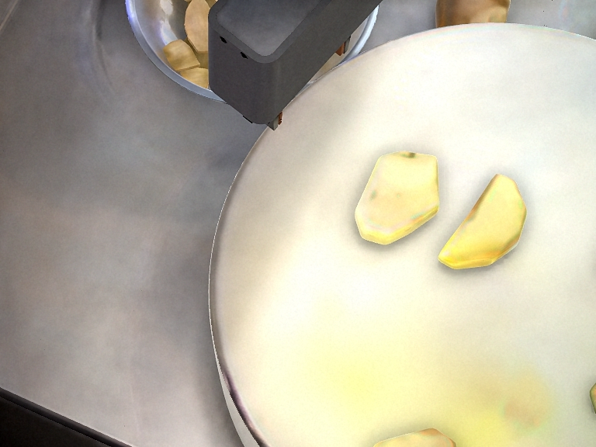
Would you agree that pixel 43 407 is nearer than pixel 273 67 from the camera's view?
No

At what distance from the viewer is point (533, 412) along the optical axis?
115.4cm

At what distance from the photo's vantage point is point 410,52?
124.5 cm

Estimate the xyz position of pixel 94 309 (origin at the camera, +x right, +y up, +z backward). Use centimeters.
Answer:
(-13.9, -5.9, -126.7)

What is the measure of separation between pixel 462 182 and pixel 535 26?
126mm

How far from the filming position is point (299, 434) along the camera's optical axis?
1.151 metres

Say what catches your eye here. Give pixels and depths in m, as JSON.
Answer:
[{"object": "peeled yellow ginger chunk", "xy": [489, 240], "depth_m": 1.179}]

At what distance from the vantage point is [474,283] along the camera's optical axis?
1.185 m

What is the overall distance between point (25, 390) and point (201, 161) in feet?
0.665

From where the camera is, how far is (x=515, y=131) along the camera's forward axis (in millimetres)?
1223

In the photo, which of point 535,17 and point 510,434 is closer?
point 510,434

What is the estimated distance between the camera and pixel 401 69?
4.071 feet

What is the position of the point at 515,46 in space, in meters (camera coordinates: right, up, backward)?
(0.146, 0.119, -1.246)

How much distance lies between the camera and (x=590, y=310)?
3.864ft

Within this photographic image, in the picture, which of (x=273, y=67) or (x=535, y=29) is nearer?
(x=273, y=67)

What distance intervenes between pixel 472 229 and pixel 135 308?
0.804ft

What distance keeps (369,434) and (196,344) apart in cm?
16.3

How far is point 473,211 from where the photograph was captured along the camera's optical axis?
1186 mm
